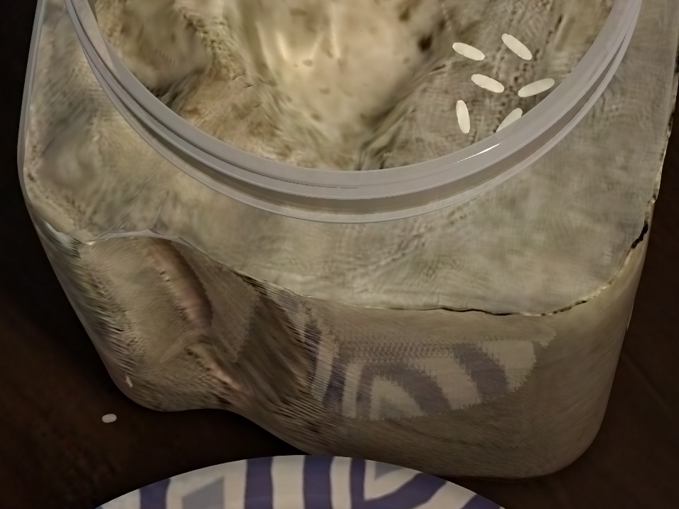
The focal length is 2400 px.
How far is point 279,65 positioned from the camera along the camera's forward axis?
0.384m

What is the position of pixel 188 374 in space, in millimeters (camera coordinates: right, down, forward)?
(-29, 23, 457)

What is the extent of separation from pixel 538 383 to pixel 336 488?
5.7 cm

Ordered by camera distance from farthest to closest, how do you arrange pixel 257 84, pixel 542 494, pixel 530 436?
1. pixel 542 494
2. pixel 530 436
3. pixel 257 84

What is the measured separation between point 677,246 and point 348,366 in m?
0.116

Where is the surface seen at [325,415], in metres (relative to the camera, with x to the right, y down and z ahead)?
(-0.002, 0.029, 0.437)

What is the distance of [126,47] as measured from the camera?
381mm

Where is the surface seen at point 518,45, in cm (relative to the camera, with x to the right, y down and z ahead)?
(2.8, -3.3, 37.6)

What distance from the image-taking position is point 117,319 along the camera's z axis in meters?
0.416

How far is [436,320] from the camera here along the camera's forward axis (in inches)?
14.61

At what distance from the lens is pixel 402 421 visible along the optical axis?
1.423ft

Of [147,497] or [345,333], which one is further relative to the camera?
[147,497]

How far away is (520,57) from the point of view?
15.01 inches

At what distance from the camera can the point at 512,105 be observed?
37.9 centimetres

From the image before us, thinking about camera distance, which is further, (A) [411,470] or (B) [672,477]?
(B) [672,477]

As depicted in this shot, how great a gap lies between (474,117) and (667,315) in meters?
0.125

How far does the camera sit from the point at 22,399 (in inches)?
19.22

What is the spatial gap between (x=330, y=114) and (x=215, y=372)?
0.084 meters

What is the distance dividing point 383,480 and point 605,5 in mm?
108

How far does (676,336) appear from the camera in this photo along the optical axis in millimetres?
487

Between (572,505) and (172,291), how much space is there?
4.19 inches

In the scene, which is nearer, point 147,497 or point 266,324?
point 266,324

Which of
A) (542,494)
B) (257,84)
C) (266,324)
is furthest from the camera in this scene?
(542,494)
